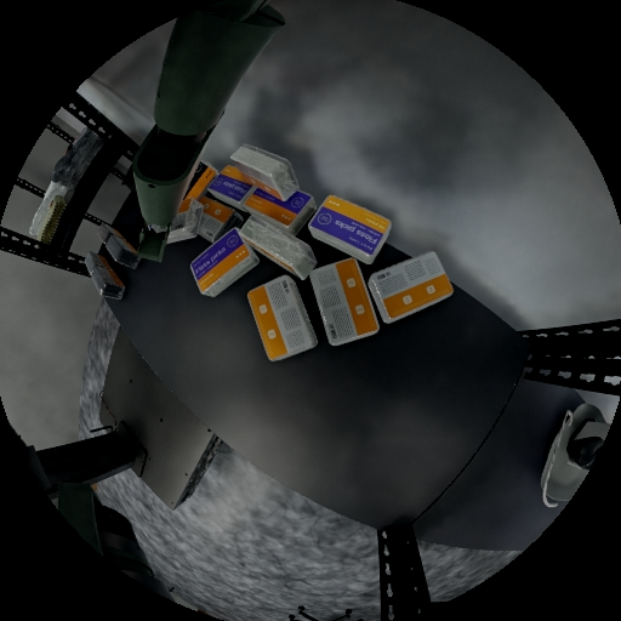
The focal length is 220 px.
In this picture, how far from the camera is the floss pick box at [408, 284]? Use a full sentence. Along the camera's viewing axis, the floss pick box at [408, 284] is 219 millimetres out.
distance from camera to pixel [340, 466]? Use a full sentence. The camera is separated from pixel [340, 466] by 233 millimetres.
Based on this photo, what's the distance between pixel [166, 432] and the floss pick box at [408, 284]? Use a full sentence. Measured in 3D, the distance from pixel [166, 432] to the floss pick box at [408, 284] is 735 millimetres.
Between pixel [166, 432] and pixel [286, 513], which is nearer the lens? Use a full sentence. The nearer to the camera, of pixel [286, 513] and pixel [166, 432], is pixel [166, 432].
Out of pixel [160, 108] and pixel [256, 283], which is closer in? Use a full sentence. Of pixel [160, 108] and pixel [256, 283], the lower depth value goes to pixel [160, 108].
